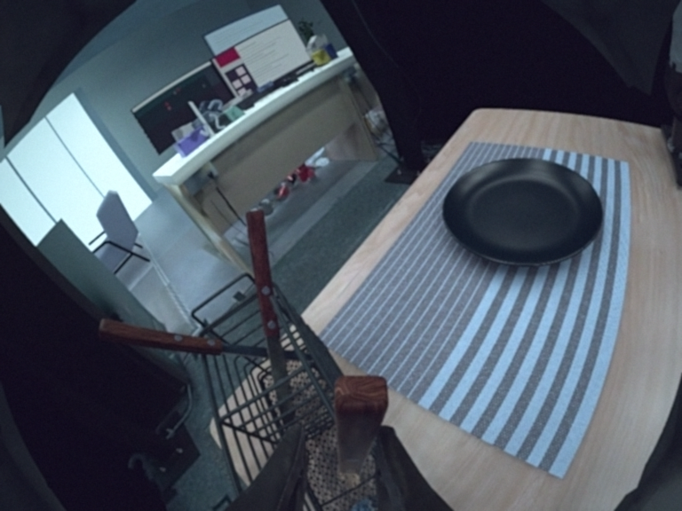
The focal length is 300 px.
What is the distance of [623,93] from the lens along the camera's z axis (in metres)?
0.862

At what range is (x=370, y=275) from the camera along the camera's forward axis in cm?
38.5

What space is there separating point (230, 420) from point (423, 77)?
5.966ft

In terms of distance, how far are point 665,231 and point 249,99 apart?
1879 mm

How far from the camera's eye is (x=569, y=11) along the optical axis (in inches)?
0.34

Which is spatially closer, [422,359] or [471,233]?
[422,359]

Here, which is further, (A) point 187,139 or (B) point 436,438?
(A) point 187,139

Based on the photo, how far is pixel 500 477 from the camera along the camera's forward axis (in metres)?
0.171

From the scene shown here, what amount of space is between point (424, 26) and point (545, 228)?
1.431 meters

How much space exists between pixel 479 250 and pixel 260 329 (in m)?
1.241

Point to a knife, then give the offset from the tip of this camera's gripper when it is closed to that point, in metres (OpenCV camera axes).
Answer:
(368, 407), offset (0.007, -0.022, -0.018)

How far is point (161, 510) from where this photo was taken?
785 mm

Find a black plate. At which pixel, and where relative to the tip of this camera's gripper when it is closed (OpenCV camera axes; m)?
[552, 215], offset (0.260, -0.110, 0.220)

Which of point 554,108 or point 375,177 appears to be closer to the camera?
point 554,108

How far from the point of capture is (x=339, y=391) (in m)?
0.073

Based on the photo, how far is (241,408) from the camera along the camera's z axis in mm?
168

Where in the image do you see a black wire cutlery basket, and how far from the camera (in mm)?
(326,373), 168 mm

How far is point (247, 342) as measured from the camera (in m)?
1.346

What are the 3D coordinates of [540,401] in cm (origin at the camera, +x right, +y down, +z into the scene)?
(16.8, 12.3, 19.7)

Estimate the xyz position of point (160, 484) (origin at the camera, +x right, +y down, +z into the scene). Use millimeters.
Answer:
(-811, 1030, 915)
